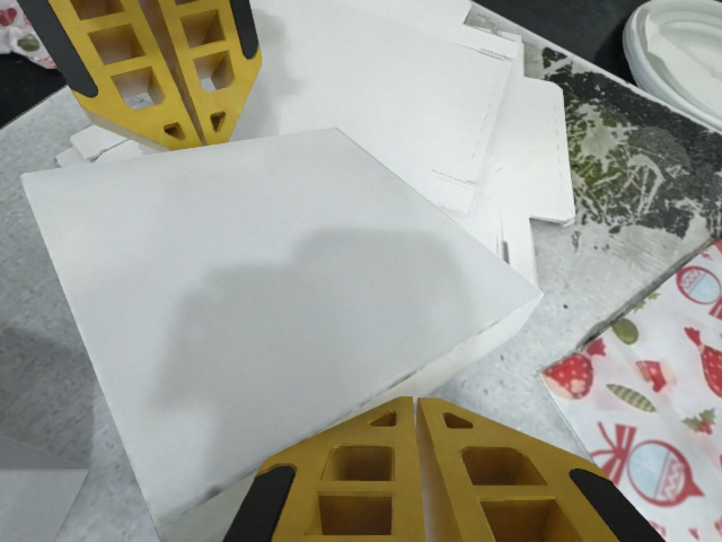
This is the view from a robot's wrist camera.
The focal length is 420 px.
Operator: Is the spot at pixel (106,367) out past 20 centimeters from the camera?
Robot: no
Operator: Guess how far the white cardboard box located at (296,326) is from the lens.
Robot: ~9.3 centimeters
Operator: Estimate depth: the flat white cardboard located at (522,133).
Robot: ~23.1 centimeters
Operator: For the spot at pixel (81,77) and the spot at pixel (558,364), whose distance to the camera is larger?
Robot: the spot at pixel (558,364)
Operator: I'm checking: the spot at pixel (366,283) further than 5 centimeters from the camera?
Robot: yes
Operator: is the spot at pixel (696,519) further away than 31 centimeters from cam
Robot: no
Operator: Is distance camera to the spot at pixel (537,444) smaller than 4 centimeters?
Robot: no
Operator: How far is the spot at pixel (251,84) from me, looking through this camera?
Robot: ~14.0 centimeters
